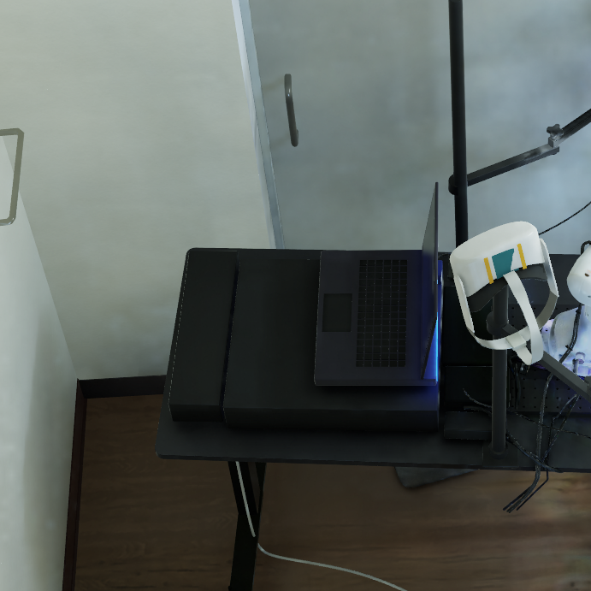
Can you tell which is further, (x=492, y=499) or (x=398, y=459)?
(x=492, y=499)

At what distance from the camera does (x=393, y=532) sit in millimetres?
5080

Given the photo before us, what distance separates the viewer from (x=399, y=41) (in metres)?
4.538

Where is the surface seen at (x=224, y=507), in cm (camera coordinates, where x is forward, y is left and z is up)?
(517.3, 19.4, -57.9)

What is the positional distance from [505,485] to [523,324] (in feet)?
2.706

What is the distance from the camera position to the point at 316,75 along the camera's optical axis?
462.7 centimetres

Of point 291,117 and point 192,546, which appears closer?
point 291,117

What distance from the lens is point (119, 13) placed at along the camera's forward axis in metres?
4.239

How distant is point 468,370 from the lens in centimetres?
434.2

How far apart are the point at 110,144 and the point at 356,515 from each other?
1.260m

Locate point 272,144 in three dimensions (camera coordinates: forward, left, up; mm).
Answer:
(4823, 59, 386)

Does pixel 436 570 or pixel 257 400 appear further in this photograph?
pixel 436 570

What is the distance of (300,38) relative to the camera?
14.846 feet

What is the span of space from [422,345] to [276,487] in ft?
3.632

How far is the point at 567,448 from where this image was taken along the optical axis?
13.932 ft

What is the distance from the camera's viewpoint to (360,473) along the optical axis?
520.2 centimetres

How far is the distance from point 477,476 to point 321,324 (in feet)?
3.360
